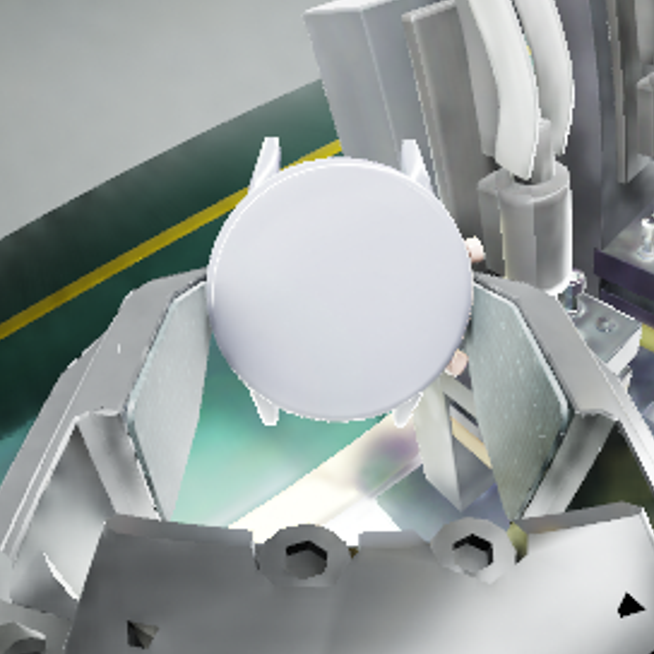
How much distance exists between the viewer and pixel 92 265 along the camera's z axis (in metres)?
0.615

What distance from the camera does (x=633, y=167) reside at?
0.614ft

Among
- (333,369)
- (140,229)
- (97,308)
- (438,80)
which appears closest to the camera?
(333,369)

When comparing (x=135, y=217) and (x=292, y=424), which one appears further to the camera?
(x=135, y=217)

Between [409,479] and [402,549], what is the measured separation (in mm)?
268

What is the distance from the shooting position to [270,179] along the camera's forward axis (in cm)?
8.9

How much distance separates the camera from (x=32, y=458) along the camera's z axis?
57 millimetres

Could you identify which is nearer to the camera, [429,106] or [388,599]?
[388,599]

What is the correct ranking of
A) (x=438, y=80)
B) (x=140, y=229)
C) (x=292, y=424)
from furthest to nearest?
(x=140, y=229) → (x=292, y=424) → (x=438, y=80)

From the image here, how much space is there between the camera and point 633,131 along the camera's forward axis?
0.578 feet

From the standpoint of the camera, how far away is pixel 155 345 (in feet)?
0.224

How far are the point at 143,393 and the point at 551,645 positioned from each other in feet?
0.175

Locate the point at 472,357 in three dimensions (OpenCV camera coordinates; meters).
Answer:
(0.028, 0.006, 0.097)

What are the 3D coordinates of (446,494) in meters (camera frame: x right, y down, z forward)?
(0.063, 0.091, 0.263)

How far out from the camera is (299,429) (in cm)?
34.9

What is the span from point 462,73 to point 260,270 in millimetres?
80

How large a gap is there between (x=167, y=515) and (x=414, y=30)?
116mm

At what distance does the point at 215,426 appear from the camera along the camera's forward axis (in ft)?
1.210

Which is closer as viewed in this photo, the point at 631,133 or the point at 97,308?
the point at 631,133

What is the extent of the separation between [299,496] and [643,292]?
0.716 ft

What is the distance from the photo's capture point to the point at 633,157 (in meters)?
0.184

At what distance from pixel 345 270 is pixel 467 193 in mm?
69

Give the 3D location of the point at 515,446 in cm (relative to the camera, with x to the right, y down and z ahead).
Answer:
(2.9, 1.9, 7.5)
